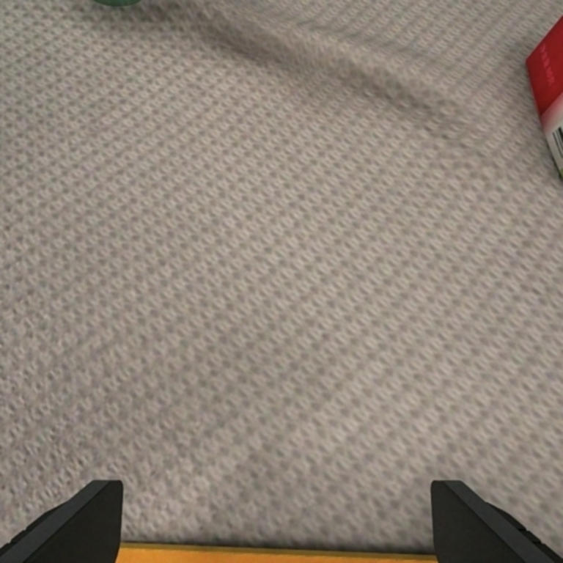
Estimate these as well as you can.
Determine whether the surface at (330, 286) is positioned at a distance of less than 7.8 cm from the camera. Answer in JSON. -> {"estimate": false}
